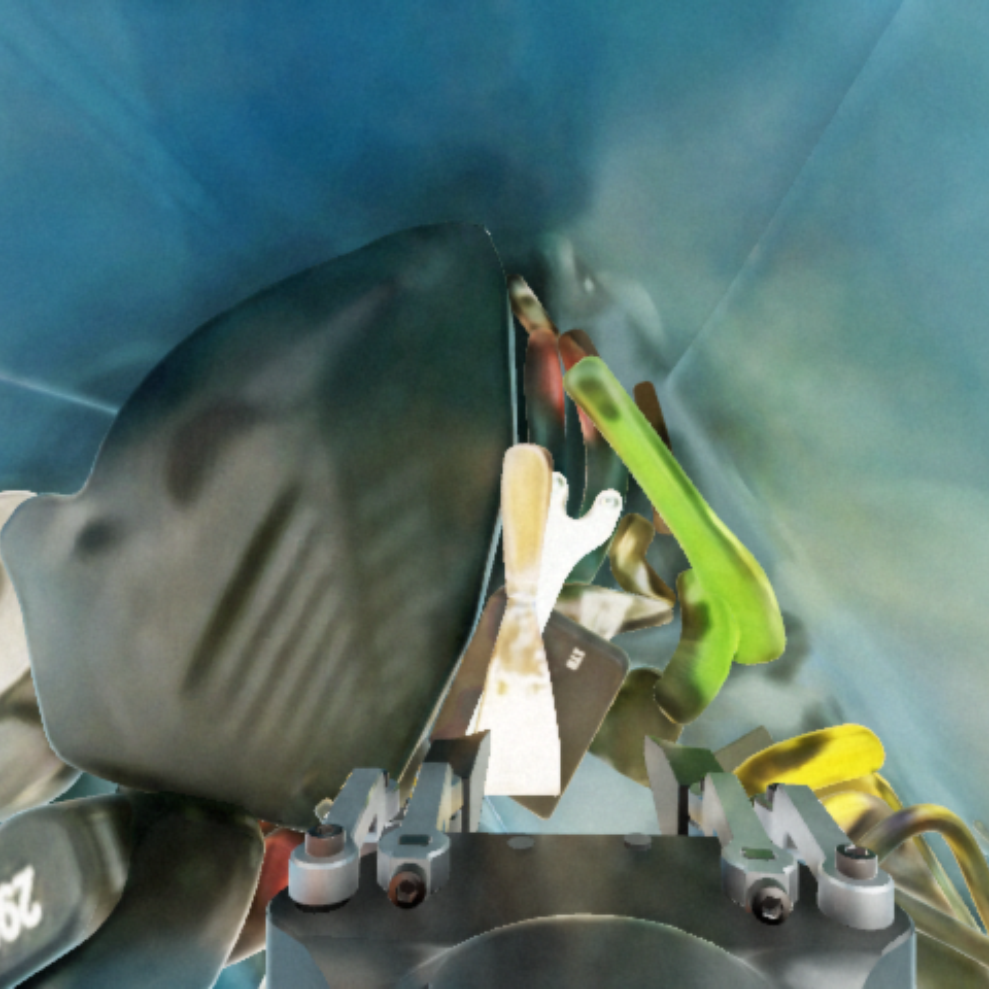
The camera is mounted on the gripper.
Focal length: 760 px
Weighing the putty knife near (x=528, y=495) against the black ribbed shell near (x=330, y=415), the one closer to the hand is the black ribbed shell.
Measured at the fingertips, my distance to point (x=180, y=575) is 153mm.
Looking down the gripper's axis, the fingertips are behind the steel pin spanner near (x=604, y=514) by 183mm.
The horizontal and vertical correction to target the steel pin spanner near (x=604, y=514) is 24mm to the right and 65mm up.
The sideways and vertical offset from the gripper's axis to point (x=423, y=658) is 72mm to the left and 11mm down.
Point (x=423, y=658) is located 188mm from the end effector's fingertips.
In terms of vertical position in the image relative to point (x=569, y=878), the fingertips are further up.
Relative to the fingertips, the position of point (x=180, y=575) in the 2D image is higher.
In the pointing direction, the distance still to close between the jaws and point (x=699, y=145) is 29mm.
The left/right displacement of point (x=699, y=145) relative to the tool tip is 45mm to the right.
